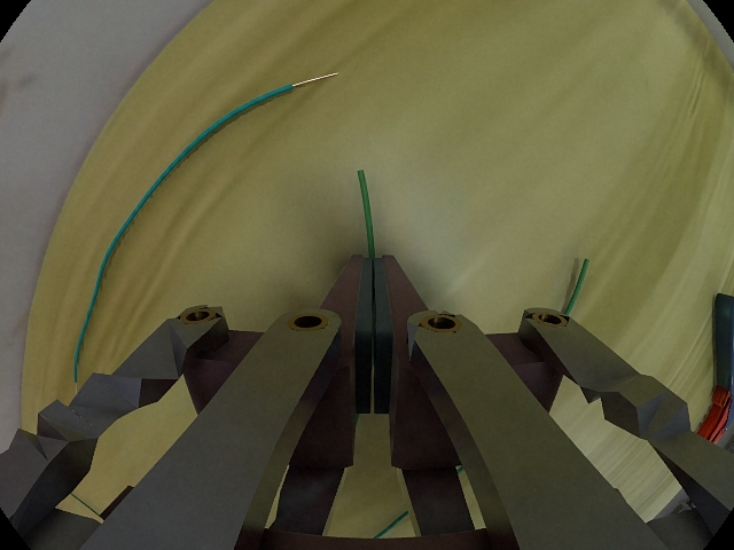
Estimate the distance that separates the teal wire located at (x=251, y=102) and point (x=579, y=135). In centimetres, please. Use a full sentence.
The 3D distance between the teal wire located at (x=251, y=102) and point (x=579, y=135) comes to 14.4 centimetres.
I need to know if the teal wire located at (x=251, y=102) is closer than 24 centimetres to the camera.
yes
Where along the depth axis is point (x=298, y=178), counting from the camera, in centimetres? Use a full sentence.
Relative to the camera, point (x=298, y=178) sits at a depth of 10.9 centimetres.
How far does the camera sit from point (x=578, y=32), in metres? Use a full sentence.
Point (x=578, y=32) is at a depth of 0.094 metres.
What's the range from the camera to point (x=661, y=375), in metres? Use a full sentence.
The camera is separated from point (x=661, y=375) by 0.117 metres.
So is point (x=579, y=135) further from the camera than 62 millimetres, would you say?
yes
